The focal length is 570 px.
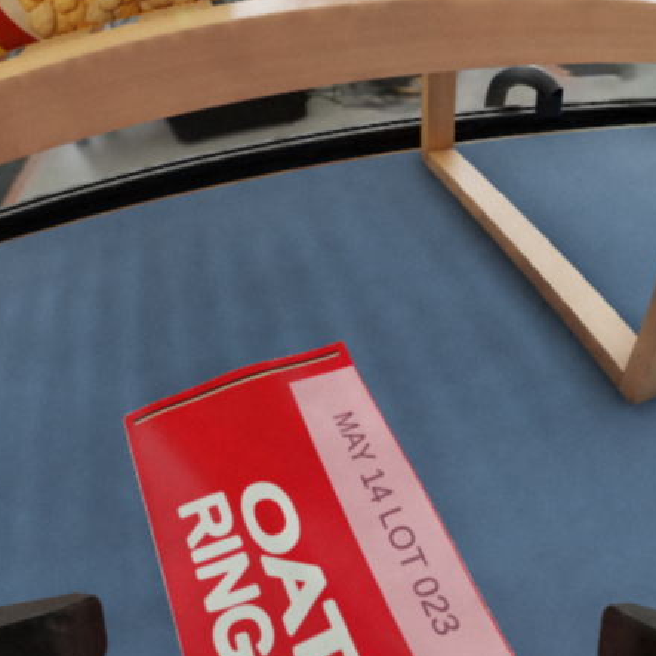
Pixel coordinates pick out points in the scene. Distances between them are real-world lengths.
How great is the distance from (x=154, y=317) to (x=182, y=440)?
228mm

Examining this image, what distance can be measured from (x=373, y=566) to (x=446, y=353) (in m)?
0.20

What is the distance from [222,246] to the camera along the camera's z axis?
0.34m

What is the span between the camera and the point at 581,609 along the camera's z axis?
0.541ft

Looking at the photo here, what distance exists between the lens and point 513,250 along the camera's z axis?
0.995 ft

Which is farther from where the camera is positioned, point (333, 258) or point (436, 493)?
point (333, 258)

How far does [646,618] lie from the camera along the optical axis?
6.3 cm

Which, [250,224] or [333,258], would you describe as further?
[250,224]

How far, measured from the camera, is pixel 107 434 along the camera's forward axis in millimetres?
242

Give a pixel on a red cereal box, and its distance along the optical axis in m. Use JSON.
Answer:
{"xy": [248, 483], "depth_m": 0.076}

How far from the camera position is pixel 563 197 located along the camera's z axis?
355 mm

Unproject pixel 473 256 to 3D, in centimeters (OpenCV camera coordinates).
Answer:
(8.1, -4.0, 31.3)

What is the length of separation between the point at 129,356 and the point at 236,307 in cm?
6.1

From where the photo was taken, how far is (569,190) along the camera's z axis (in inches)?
14.26

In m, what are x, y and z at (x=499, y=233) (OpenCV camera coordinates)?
(0.097, -0.054, 0.314)

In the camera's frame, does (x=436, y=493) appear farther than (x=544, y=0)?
Yes

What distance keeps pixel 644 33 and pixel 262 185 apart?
0.31m

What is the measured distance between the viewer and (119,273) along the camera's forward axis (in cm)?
33.2
